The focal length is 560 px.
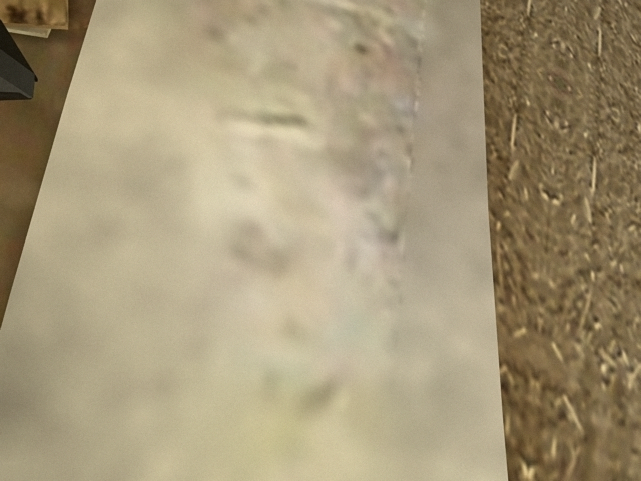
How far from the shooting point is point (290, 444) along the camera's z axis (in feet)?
0.597

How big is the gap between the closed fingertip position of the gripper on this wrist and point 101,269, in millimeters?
35

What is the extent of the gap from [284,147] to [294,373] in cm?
8.8

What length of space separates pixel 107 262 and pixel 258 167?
0.216 feet

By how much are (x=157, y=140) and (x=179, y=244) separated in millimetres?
42

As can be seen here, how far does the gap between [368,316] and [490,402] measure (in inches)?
2.16

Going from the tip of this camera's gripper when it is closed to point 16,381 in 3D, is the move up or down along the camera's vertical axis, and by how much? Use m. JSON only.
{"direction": "down", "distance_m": 0.021}

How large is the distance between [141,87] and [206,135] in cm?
3.0

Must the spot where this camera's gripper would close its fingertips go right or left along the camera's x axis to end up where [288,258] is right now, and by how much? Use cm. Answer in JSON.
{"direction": "right", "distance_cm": 6.9}

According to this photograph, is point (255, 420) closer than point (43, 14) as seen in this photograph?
Yes

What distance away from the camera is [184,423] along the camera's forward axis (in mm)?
175

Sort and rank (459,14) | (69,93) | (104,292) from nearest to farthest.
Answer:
(104,292) < (69,93) < (459,14)

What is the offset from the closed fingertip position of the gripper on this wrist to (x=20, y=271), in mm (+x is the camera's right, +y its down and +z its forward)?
(-15, -11, 25)

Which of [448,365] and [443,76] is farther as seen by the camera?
[443,76]

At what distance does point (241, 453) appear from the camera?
0.177m

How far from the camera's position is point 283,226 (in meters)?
0.210

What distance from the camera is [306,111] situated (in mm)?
232

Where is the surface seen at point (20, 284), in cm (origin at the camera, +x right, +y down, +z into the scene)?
(-9.4, 1.4, 17.7)

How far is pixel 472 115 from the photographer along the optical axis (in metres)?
0.257

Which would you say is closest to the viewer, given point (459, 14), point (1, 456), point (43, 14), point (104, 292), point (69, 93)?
point (1, 456)

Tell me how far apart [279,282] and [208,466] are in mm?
65

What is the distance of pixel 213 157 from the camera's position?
21.2 cm

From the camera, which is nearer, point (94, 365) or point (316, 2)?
point (94, 365)

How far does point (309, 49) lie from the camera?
0.244m

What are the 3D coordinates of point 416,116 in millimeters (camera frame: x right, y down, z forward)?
(43, -55, 248)

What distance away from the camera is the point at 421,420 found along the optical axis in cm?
19.8

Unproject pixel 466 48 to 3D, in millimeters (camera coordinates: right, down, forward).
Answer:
(71, -93, 272)
